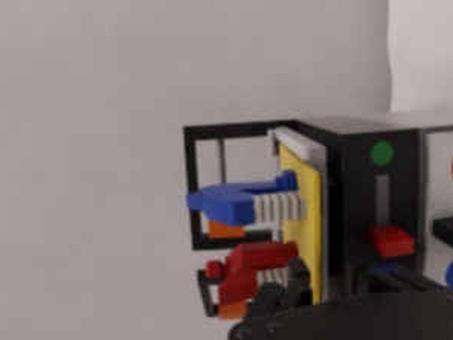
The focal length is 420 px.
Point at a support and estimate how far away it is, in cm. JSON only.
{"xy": [290, 206], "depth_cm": 22.1}
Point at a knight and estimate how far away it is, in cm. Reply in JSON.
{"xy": [237, 200], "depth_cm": 22.4}
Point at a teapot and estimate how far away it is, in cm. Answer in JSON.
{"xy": [247, 259], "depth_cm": 24.7}
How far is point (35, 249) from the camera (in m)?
0.63
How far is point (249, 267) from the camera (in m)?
0.24
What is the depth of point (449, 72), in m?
0.35
